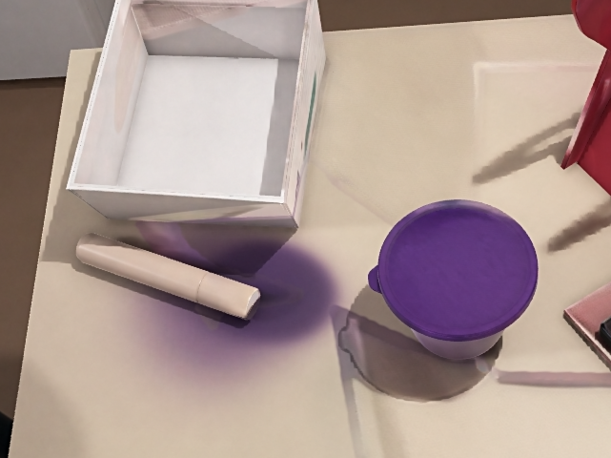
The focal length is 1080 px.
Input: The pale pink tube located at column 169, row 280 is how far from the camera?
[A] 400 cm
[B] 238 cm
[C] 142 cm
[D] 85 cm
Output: D
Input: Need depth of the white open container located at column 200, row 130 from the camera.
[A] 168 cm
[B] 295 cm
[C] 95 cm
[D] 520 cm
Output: C
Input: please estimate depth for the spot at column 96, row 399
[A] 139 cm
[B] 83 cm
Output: B
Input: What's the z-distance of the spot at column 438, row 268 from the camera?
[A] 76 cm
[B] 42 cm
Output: A
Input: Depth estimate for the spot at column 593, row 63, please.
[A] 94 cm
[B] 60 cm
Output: A
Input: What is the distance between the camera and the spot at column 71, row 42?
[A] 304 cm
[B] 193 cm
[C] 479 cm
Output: B
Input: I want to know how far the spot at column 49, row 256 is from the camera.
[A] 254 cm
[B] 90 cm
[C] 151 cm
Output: B
